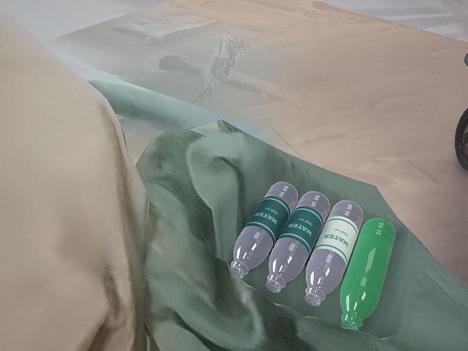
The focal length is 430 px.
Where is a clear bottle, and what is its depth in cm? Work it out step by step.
Position in the image: (337, 230)
Edges: (315, 246), (348, 259)
Size in pixels = √((348 - 315)² + (259 - 246)²) = 35 px
Physical size ≈ 5.0 cm
Distance = focal length × physical size / size in pixels = 430 × 5.0 / 35 = 61.4 cm
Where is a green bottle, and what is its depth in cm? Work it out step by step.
Position in the image: (370, 243)
Edges: (347, 269), (384, 279)
Size in pixels = √((384 - 347)² + (279 - 269)²) = 38 px
Physical size ≈ 5.1 cm
Distance = focal length × physical size / size in pixels = 430 × 5.1 / 38 = 57.7 cm
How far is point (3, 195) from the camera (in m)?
0.366
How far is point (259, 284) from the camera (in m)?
0.625
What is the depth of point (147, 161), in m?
0.560
